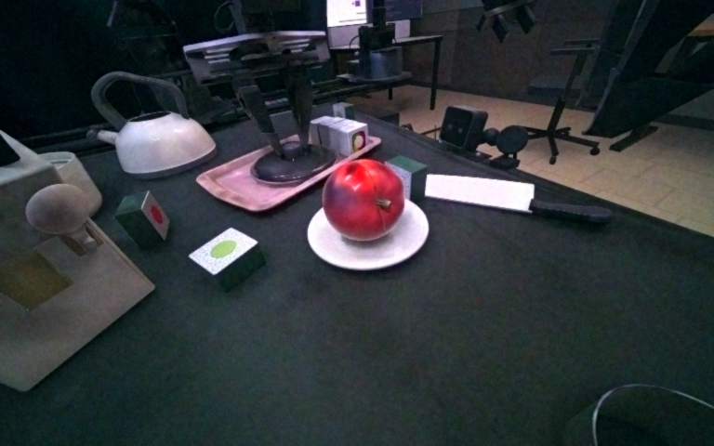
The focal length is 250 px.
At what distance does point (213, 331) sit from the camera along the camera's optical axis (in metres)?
0.156

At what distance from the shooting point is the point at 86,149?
0.465m

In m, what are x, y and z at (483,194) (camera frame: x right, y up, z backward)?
(0.122, 0.027, -0.241)

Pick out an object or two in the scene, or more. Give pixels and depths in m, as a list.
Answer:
- white kettle (183, 143): 0.348 m
- small green block (146, 231): 0.223 m
- knife (465, 192): 0.247 m
- pink tray (231, 176): 0.331 m
- red toy apple (348, 199): 0.167 m

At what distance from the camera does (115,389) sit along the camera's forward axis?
0.134m

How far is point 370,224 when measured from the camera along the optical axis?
0.565 feet

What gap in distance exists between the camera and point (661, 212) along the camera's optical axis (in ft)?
4.318

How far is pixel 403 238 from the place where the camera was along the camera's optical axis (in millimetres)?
202

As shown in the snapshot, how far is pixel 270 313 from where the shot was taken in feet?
0.533

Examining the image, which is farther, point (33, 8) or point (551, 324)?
point (33, 8)

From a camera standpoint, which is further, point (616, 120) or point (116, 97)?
point (116, 97)

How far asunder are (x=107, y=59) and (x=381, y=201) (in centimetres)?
79.4

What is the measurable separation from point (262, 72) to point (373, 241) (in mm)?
247

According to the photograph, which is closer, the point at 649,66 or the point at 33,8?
the point at 649,66

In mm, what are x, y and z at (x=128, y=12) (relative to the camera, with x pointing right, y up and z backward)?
(-381, 352, -419)

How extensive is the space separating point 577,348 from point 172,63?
2.297 feet

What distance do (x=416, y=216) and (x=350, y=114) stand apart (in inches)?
11.93

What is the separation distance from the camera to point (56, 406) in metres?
0.130
